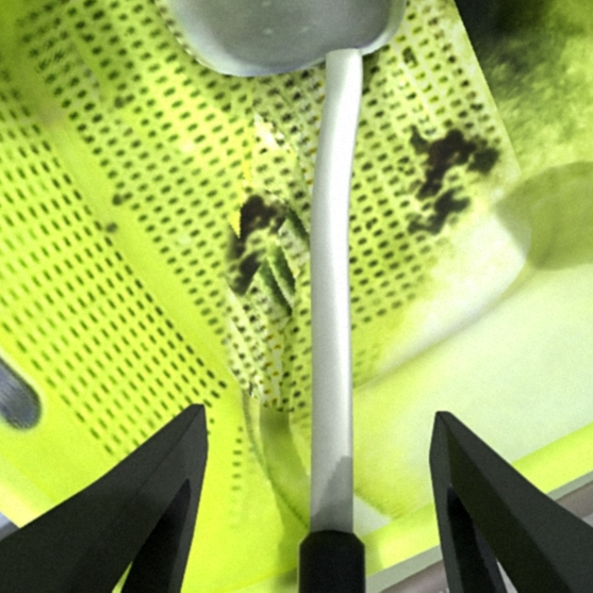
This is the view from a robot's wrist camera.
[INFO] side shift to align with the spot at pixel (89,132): 10.2 cm left
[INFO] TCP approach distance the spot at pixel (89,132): 13.3 cm
